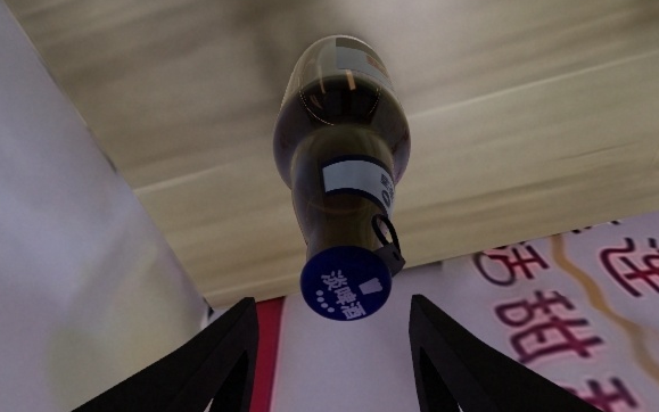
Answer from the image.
Query: distance from camera to the brown beer bottle at (346, 103)? I need it in cm.
Result: 17.8 cm
Query: distance from camera to the surface at (400, 240)? I need it in cm.
Result: 38.2 cm
Query: distance from camera to the surface at (52, 6)? I need it in cm.
Result: 28.1 cm
Query: distance from camera to the surface at (276, 196)? I need it in cm.
Result: 35.7 cm
Query: distance from camera to the surface at (138, 60)? I need it in cm.
Result: 29.9 cm
Query: distance from camera to the surface at (198, 99)? I need it in cm.
Result: 31.3 cm
Query: Is the surface at (451, 355) further away from the camera than the surface at (54, 33)?
Result: no
Query: What's the spatial distance between the brown beer bottle at (346, 103) and the surface at (276, 196)? I need it in cm.
Result: 19.1 cm
